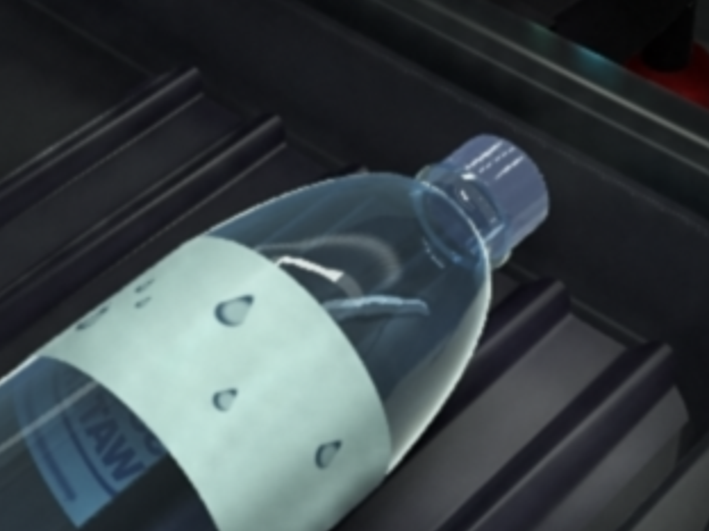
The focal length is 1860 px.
* **far object pixel x=312, y=366 vs pixel x=566, y=393:** pixel x=566, y=393
* **sensor-to-pixel x=207, y=119 distance:** 0.278 m
* **measured distance the water bottle @ x=226, y=443 to pixel x=207, y=119:** 0.093 m
